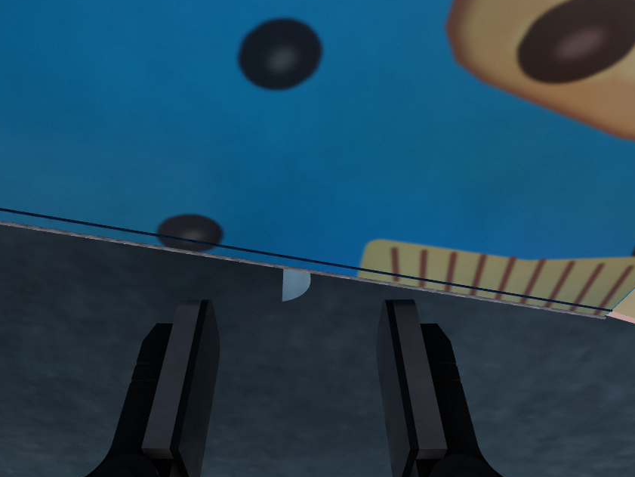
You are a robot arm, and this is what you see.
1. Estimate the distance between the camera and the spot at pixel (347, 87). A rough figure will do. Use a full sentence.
The camera sees the spot at pixel (347, 87) at a depth of 0.06m.
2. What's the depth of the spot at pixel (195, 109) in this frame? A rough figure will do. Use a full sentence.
The camera is separated from the spot at pixel (195, 109) by 0.07m.
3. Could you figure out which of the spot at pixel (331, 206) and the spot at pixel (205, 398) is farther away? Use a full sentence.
Measured from the camera, the farther of the spot at pixel (331, 206) and the spot at pixel (205, 398) is the spot at pixel (205, 398).
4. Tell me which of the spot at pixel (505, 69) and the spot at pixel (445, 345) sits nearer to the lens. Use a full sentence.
Comparing the spot at pixel (505, 69) with the spot at pixel (445, 345), the nearer to the camera is the spot at pixel (505, 69).
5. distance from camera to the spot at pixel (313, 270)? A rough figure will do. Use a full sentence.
The camera is separated from the spot at pixel (313, 270) by 0.09m.
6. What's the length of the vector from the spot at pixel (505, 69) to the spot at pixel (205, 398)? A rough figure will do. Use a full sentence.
A straight line from the spot at pixel (505, 69) to the spot at pixel (205, 398) would be 0.09m long.
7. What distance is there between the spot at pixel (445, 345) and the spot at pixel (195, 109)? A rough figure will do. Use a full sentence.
As the crow flies, the spot at pixel (445, 345) to the spot at pixel (195, 109) is 0.07m.
